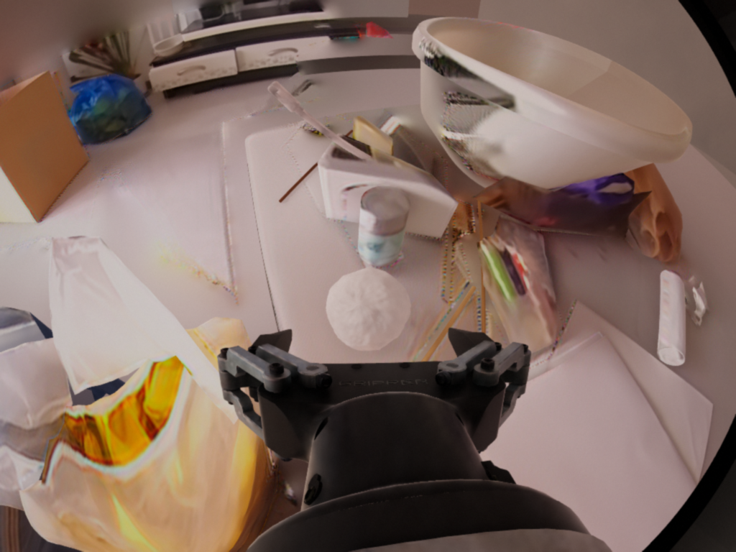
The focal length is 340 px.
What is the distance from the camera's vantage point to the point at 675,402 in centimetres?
25.4

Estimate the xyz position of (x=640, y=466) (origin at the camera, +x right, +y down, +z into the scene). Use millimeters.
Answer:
(254, 177, 215)

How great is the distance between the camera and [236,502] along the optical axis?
1.147ft

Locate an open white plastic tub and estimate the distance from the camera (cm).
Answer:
[509,119], 26.2 cm

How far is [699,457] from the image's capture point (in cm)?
21.2

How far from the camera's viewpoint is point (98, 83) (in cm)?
117.0

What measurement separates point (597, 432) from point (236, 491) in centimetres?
41.6

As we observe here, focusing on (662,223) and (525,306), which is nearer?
(525,306)

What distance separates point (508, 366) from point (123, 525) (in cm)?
35.9

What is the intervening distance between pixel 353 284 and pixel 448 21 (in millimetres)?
393

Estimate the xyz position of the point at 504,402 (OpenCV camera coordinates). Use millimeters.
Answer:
(64, 59, 146)

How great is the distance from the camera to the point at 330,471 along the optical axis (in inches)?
2.61

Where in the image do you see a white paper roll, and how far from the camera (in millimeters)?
[672,308], 299 millimeters

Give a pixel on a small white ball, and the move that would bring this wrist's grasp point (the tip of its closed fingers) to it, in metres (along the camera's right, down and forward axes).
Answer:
(352,301), offset (-0.013, -0.016, 0.020)

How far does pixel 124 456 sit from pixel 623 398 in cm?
49.3

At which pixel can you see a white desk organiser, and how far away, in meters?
[344,167], 0.334 meters

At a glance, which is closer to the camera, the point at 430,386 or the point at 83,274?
the point at 430,386

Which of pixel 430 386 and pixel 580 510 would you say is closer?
pixel 430 386

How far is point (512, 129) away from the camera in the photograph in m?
0.271

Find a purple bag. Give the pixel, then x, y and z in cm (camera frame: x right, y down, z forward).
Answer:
(545,208), at (21.0, -7.9, 36.5)

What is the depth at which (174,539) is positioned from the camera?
216mm

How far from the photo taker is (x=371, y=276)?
266mm
